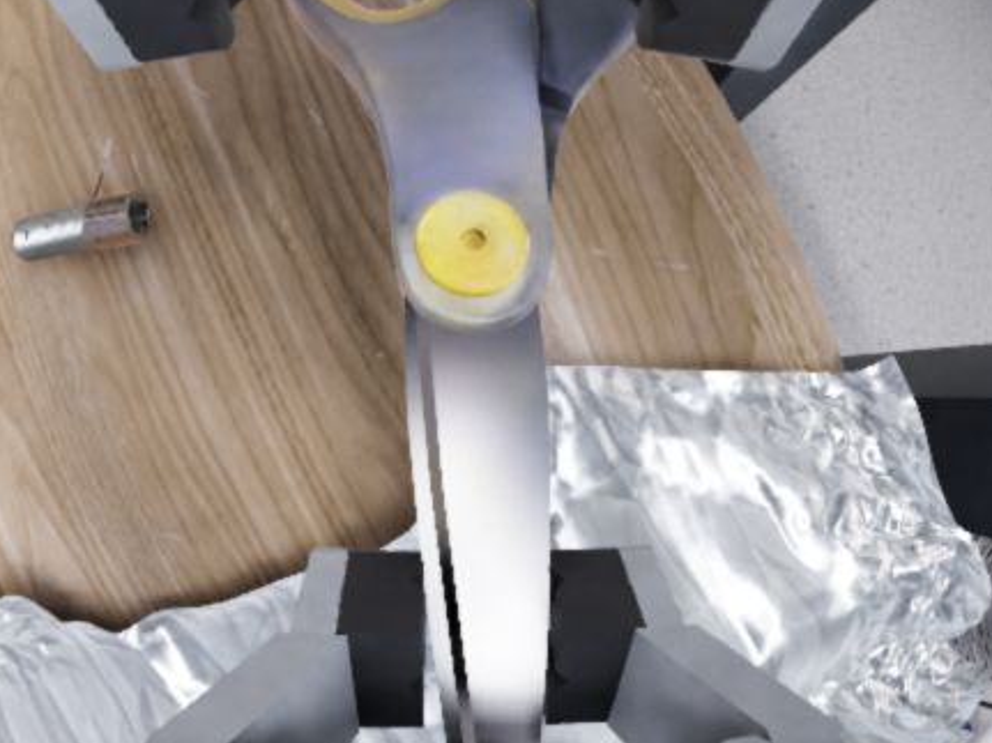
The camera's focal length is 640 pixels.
1. Quick one: fingertip distance to the scissors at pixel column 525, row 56 in mm?
Approximately 75 millimetres
2. Quick one: fingertip distance to the threaded metal cylinder in mm?
Approximately 230 millimetres
3. Quick one: fingertip distance to the spot at pixel column 86, row 491 in mm?
Approximately 237 millimetres
